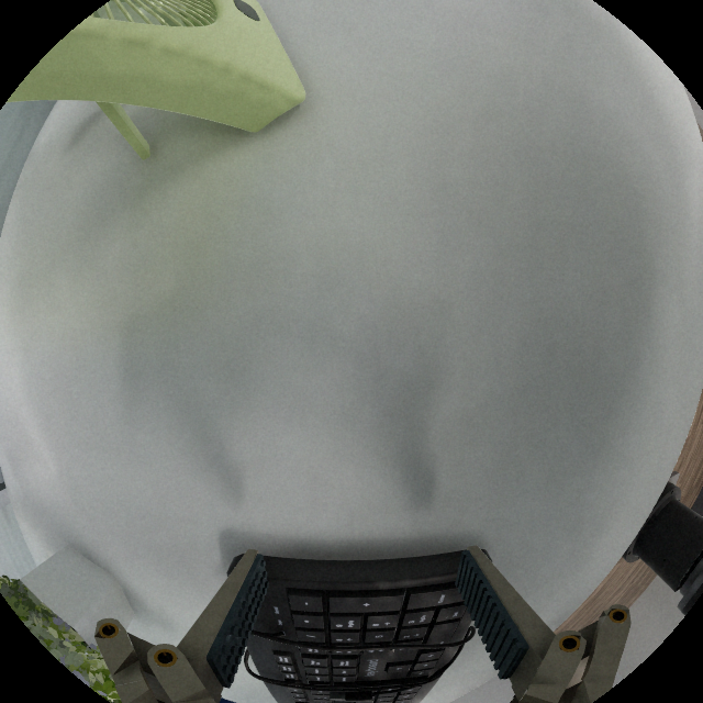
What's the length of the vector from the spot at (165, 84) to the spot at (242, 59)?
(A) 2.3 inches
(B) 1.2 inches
B
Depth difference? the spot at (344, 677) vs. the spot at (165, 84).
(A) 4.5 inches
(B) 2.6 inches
B
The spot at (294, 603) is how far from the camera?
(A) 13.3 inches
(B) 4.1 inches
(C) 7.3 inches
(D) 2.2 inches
B
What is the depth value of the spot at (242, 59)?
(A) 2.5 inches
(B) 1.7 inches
A
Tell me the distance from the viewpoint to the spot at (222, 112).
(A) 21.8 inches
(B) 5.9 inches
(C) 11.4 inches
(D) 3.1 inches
D
